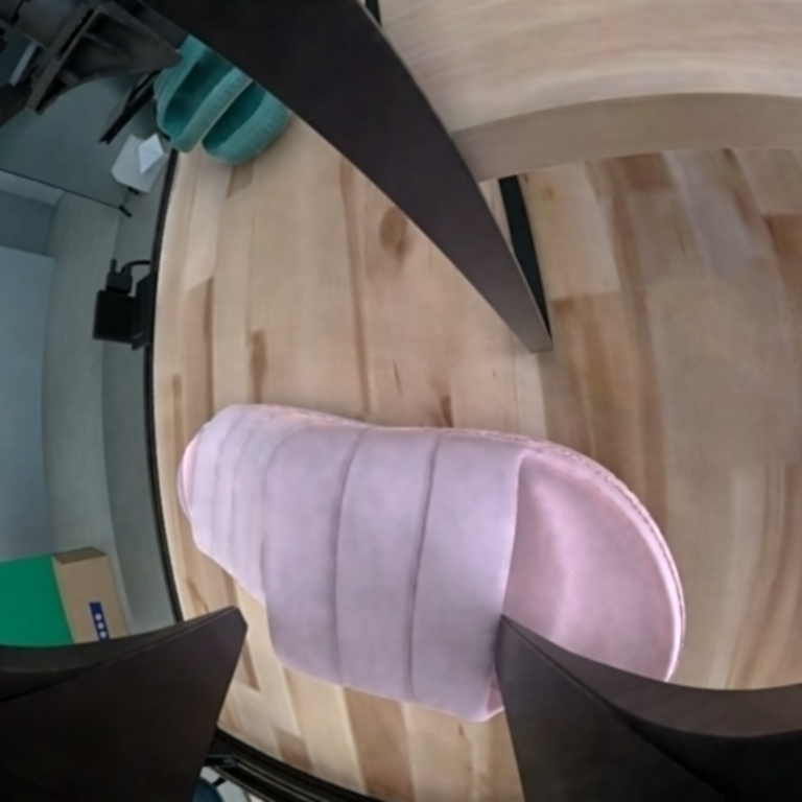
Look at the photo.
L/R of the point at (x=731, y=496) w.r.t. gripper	right
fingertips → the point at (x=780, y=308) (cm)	21.6
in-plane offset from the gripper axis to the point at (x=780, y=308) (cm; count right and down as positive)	18.6, -8.9
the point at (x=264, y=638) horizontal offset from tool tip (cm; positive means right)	-8.9
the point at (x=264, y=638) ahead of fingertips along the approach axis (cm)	7.7
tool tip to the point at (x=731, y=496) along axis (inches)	1.4
